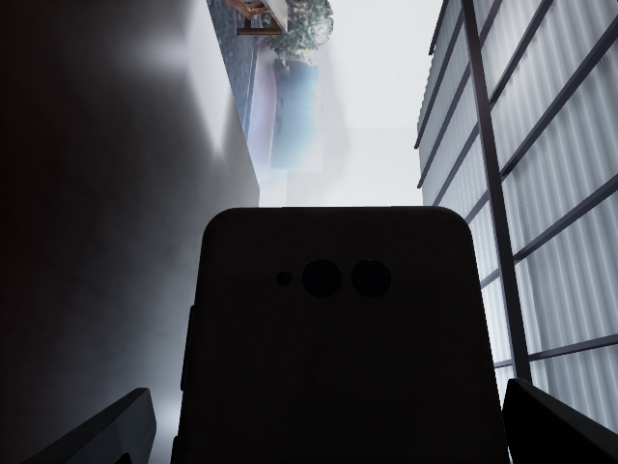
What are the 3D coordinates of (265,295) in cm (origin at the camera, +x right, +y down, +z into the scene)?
(-1.2, 1.7, 11.3)

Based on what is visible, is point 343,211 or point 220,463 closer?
point 220,463

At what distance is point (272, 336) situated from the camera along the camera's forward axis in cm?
10.8

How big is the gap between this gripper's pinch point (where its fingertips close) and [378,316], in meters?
0.025

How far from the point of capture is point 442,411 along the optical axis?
0.099 meters

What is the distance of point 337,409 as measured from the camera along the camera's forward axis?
100mm

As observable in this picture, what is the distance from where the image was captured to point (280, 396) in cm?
10.2

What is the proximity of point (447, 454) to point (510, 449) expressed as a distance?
0.064 ft

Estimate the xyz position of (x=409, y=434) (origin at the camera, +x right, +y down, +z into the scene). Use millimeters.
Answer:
(23, 46, 98)

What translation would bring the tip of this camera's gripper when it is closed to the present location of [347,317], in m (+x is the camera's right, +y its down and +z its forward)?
(0.005, -0.021, 0.000)

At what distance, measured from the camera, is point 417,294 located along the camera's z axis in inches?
4.39

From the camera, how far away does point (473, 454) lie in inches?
3.76

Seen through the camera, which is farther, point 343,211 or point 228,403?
point 343,211

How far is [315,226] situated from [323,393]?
44 millimetres

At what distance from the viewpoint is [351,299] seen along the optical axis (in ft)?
0.366

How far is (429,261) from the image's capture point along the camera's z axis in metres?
0.115

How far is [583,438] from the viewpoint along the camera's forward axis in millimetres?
75

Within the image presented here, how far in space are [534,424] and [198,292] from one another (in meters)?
0.084

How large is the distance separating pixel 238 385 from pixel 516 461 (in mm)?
67

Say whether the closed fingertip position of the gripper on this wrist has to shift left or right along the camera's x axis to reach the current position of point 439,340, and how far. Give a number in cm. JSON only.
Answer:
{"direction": "right", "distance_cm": 2.8}

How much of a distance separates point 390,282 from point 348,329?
17 mm

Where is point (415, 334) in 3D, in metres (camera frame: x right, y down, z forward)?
(0.027, 0.026, 0.107)

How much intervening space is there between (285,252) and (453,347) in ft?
0.161
